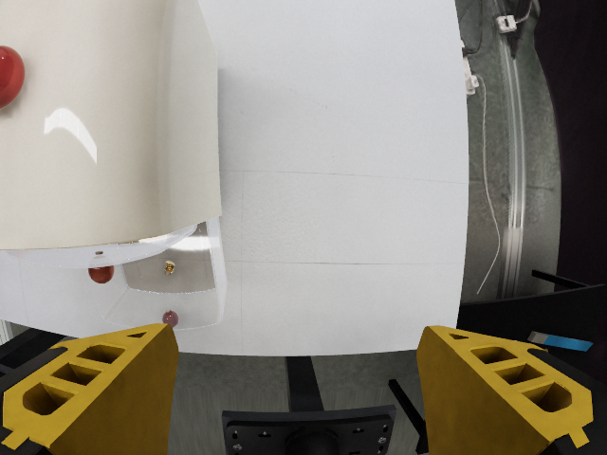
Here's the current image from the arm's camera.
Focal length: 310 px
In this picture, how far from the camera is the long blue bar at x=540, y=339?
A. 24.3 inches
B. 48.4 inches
A.
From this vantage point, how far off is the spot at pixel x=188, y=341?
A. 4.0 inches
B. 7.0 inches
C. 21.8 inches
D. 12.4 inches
D.
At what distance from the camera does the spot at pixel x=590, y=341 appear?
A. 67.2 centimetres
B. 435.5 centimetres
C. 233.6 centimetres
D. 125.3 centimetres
A.
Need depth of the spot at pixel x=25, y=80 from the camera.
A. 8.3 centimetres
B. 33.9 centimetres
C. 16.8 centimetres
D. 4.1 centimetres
A.
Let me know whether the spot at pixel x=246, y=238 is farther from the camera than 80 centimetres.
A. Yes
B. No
B.
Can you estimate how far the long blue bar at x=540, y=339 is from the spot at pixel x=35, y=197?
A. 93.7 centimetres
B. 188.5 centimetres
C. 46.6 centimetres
A.
